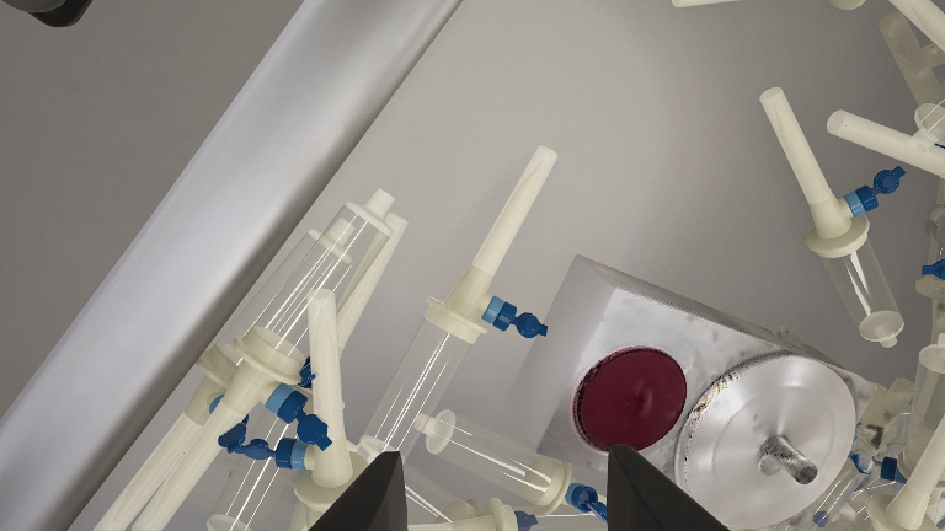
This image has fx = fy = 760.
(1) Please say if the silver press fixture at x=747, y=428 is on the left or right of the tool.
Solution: Confirmed: right.
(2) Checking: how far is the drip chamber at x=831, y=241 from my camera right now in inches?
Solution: Close to 8.8 in.
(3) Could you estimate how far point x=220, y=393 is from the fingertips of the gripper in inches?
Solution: 3.7 in away.
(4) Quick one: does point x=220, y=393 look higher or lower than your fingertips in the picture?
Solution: In the picture, point x=220, y=393 appears higher than the fingertips.
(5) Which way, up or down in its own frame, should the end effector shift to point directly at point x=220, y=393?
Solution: To aim directly at point x=220, y=393, the end effector must shift, in its own frame, down.
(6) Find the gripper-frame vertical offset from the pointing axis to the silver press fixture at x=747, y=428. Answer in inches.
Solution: The up/down move of the end effector in its own frame that lines it up with the silver press fixture at x=747, y=428 is 2.0 in down.
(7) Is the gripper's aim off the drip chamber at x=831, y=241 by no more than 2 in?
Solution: No
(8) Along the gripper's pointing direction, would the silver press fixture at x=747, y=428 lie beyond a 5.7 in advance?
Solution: No
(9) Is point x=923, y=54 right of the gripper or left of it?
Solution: Right, I think.
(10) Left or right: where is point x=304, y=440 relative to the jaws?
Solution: Left.
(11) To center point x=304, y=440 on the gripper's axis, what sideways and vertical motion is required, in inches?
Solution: To center point x=304, y=440 on the tool axis, the gripper moves 1.7 in to the left and 1.2 in down.
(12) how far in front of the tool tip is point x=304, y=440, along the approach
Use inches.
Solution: Still 2.0 in.
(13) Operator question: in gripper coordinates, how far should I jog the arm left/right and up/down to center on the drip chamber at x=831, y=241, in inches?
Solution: It's 4.0 in to the right and 0.4 in down.
